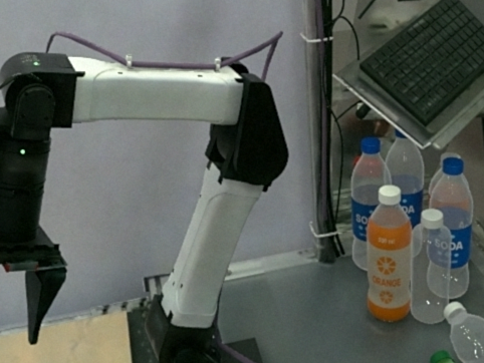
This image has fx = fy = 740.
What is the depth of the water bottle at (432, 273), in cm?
104.4
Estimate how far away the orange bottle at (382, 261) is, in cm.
105.0
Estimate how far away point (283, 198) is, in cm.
123.9
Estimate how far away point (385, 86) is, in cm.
109.2
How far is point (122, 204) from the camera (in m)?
1.168
